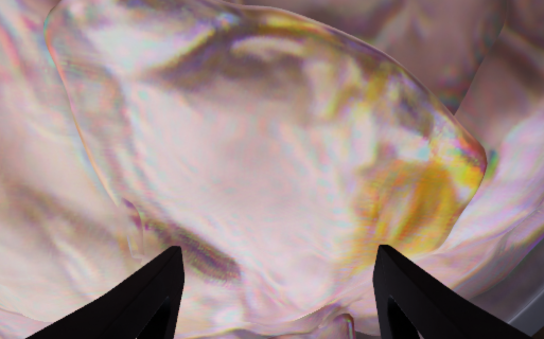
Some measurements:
### the depth at the spot at (x=31, y=308)? Use cm. Number only.
12.6

### What is the depth value of the spot at (x=73, y=82)? Use cm. Number only.
9.4

### what's the gap in depth from the spot at (x=17, y=6) to the spot at (x=296, y=234)
Use cm. Number only.
3.7

### From the camera, how far is the spot at (x=177, y=184)? Use cm. Number only.
11.4

